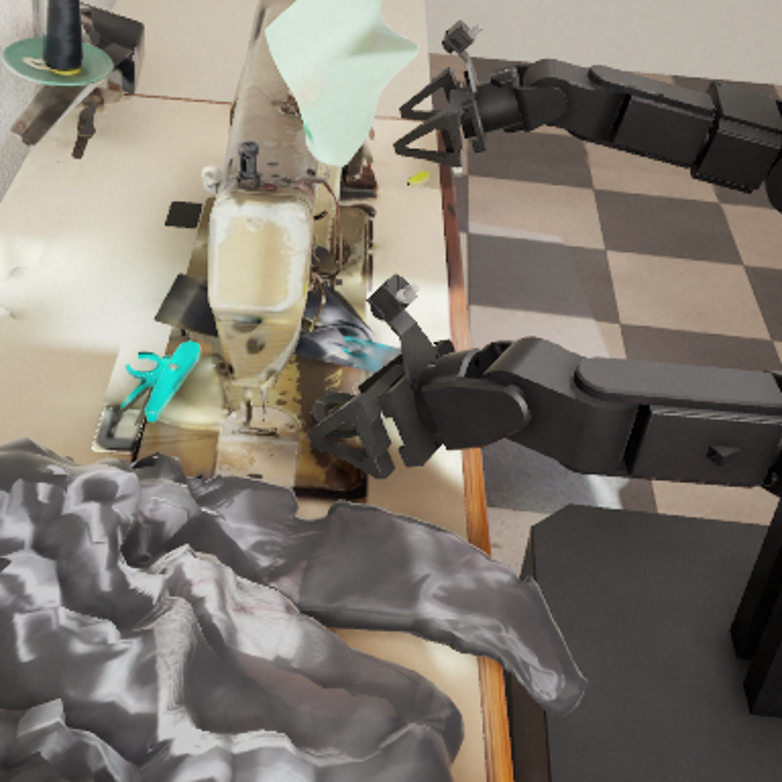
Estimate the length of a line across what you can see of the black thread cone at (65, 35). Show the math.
Real size ≈ 4.2 cm
Endpoints: (42, 35), (81, 35)
Size in pixels = 81 - 42 = 39 px
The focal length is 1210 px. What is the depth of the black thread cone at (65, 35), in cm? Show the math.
Distance from the camera = focal length · real size / size in pixels = 1210 · 4.2 / 39 = 130.3 cm
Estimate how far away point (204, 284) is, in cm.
117.8
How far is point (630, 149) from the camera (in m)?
1.405
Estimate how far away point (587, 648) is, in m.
1.593
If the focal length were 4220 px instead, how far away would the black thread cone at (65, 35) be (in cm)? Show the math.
Distance from the camera = focal length · real size / size in pixels = 4220 · 4.2 / 39 = 454.5 cm
